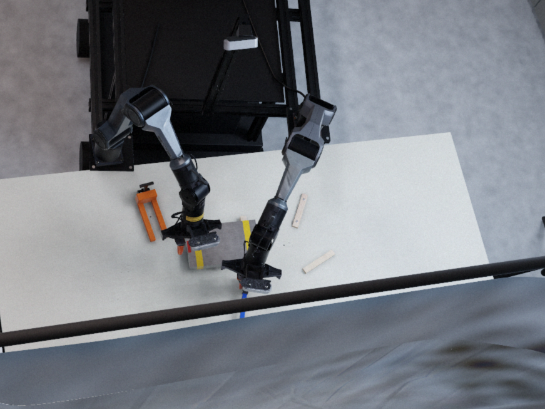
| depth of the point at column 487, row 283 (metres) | 2.02 |
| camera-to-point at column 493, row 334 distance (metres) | 2.34 |
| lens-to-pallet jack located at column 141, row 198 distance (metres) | 3.17 |
